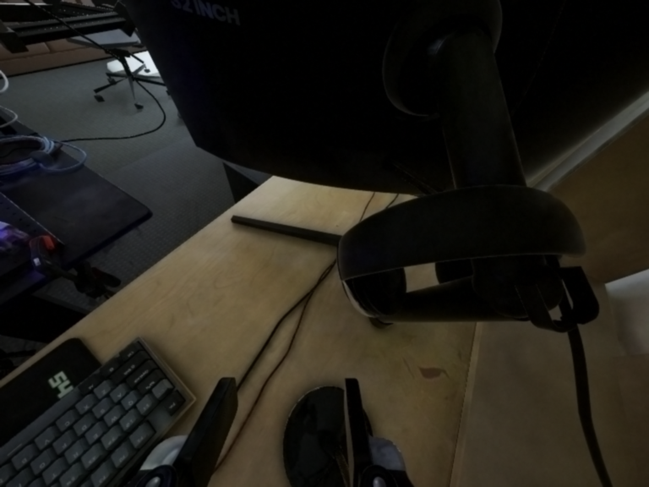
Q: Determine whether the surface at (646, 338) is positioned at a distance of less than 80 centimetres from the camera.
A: Yes.
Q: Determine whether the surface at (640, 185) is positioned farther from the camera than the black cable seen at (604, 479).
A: Yes.
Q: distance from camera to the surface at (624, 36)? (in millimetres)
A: 196 millimetres.
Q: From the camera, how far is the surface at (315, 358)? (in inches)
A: 13.6 inches.
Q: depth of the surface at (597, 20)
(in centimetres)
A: 18.4 centimetres.
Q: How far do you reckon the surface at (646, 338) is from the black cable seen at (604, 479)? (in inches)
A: 18.4 inches.
